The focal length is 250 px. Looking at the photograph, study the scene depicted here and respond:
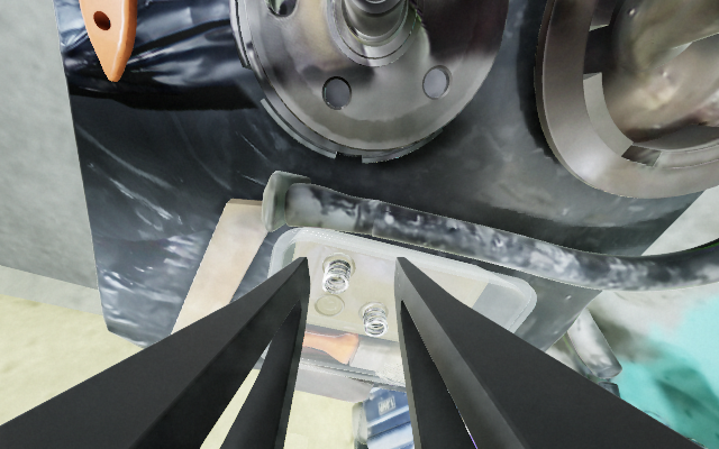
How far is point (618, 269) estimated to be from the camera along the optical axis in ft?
0.468

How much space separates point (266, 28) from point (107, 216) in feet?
0.565

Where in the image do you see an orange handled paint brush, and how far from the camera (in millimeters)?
(101, 35), 120 millimeters

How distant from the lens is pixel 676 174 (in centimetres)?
13.2

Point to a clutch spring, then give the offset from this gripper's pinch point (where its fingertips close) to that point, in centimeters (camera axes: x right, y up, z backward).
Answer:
(347, 274), offset (-0.6, -1.8, -8.4)

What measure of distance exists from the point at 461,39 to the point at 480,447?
5.16 inches

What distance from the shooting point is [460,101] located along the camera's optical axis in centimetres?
11.6

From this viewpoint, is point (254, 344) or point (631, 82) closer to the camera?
point (254, 344)

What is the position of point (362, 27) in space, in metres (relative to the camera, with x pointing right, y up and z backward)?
(0.001, 0.068, -0.085)

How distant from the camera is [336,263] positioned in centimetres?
17.9

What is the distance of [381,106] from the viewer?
11.4 cm

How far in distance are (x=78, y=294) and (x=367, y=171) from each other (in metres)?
1.630

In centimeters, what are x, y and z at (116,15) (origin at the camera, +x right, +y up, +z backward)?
(-11.4, 9.8, -11.6)

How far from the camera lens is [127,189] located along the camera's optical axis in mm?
165

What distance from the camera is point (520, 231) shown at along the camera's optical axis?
0.600 ft

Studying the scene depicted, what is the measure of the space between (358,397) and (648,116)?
304mm

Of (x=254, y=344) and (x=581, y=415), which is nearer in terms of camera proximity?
(x=581, y=415)

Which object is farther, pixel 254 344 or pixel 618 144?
pixel 618 144

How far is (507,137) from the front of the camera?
0.154m
